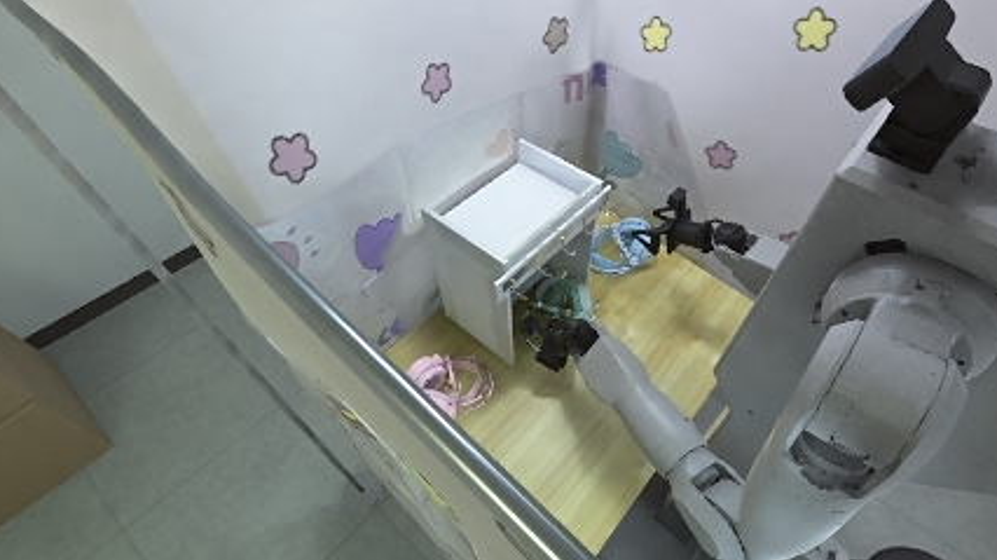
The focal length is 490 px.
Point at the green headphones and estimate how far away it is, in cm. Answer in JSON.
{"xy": [551, 289], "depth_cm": 129.5}
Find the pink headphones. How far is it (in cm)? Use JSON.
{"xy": [431, 380], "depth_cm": 117.3}
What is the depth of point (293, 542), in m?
1.662
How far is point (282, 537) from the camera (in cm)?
166.9
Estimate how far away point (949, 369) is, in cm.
41.5
